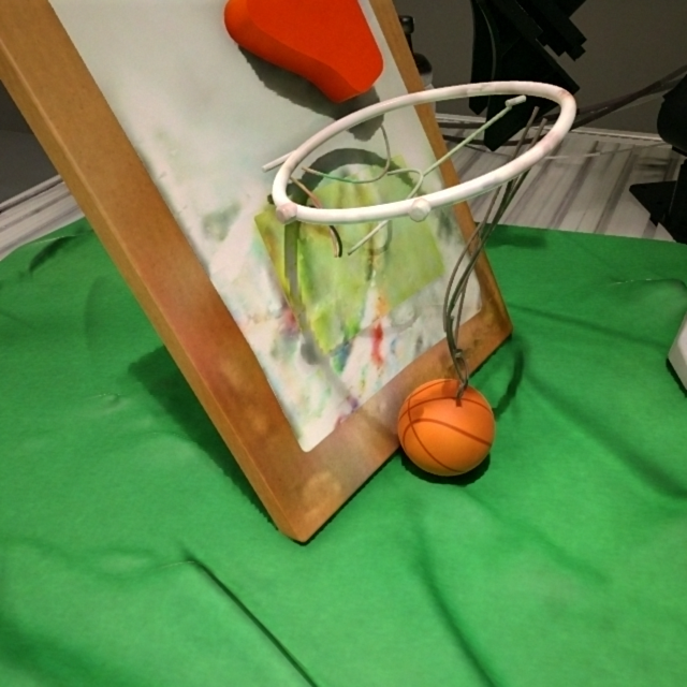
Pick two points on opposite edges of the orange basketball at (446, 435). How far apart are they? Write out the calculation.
Physical span: about 5.7 cm
Opposite edges: (446, 379), (446, 475)
Apparent span = 475 - 379 = 96 px
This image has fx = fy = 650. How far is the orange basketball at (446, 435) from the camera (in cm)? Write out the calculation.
Depth = focal length * physical span / apparent span = 650 * 5.7 / 96 = 38.6 cm
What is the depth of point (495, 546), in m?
0.362
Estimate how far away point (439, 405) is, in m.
0.376
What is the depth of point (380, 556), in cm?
36.1
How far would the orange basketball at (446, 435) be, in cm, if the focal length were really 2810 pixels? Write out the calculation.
Depth = focal length * physical span / apparent span = 2810 * 5.7 / 96 = 166.8 cm
